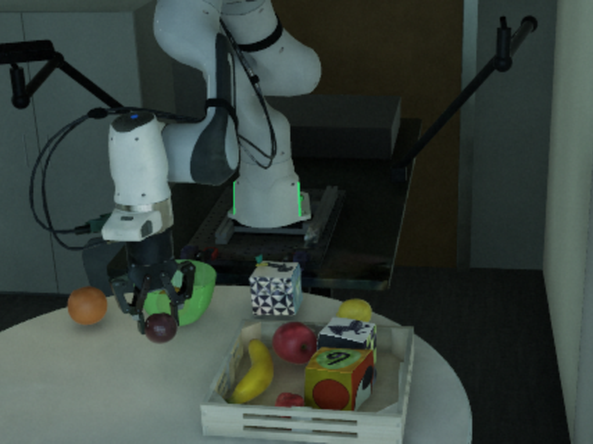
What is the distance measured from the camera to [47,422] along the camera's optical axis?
1.609 m

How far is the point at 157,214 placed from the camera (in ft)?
5.250

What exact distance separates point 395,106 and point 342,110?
158 mm

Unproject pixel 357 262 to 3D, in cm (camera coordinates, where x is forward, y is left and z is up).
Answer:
(217.7, -12.9, -8.7)

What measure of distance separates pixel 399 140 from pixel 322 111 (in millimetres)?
237

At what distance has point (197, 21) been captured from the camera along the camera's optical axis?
1709 mm

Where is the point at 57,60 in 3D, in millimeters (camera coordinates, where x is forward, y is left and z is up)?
(2358, 546, 370)

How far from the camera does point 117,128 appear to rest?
1576 millimetres

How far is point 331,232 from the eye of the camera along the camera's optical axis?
7.568ft

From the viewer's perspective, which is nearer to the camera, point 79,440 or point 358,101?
point 79,440

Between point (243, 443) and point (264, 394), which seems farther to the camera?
point (264, 394)

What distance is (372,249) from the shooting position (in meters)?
2.245

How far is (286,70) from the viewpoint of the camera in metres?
2.094

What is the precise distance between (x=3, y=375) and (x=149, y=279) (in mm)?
325

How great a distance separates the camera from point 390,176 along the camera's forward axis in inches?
103.71

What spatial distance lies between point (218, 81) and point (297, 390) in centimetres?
51.7
